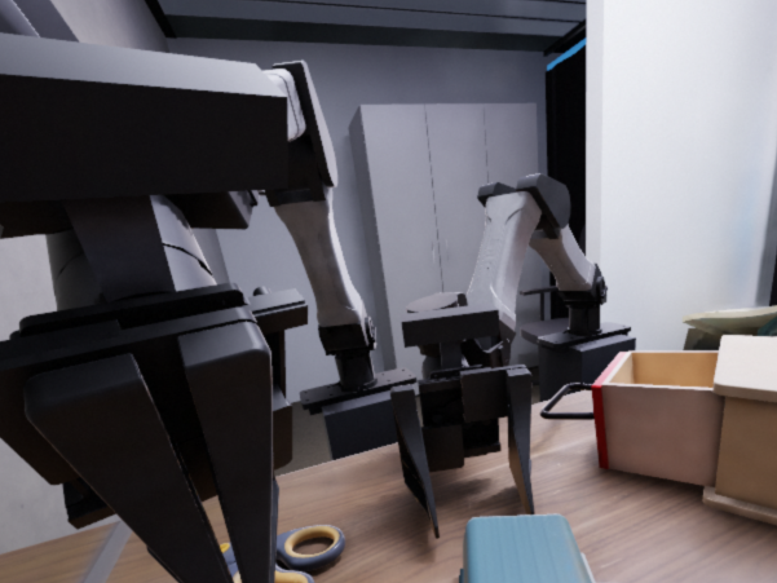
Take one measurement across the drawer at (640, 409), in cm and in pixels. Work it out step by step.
Real span ≈ 17.2 cm
Endpoints: (550, 400), (722, 419)
Span in pixels = √((722 - 550)² + (419 - 400)²) = 173 px
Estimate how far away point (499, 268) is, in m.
0.493
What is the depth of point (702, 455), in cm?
33.1
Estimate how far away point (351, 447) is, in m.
0.625
